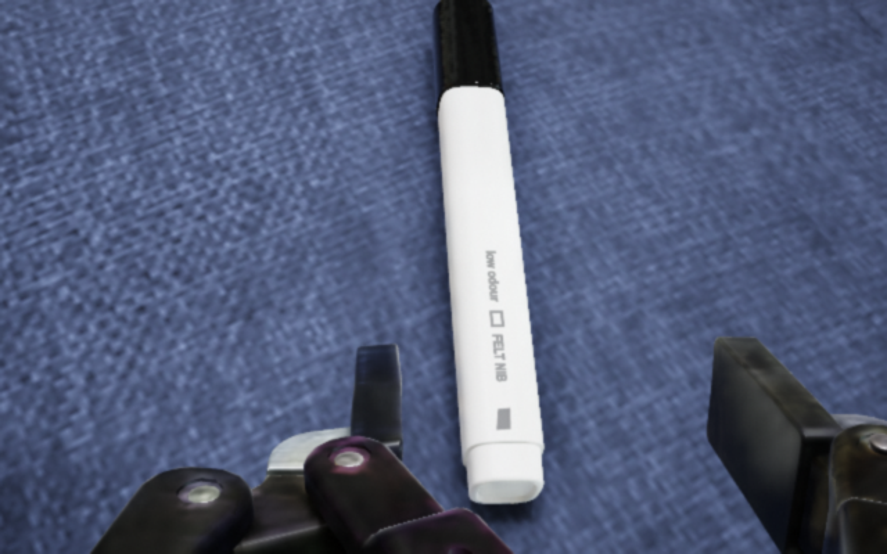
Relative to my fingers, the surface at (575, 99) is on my right.
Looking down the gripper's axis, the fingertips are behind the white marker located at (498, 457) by 1cm.
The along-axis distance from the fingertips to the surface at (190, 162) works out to 9cm.
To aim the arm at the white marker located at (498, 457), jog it 1cm to the left and 2cm down.
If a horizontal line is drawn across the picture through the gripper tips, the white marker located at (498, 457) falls below it.
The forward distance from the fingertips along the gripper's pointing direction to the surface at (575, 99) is 11cm.
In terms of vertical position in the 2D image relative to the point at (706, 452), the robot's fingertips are further up.
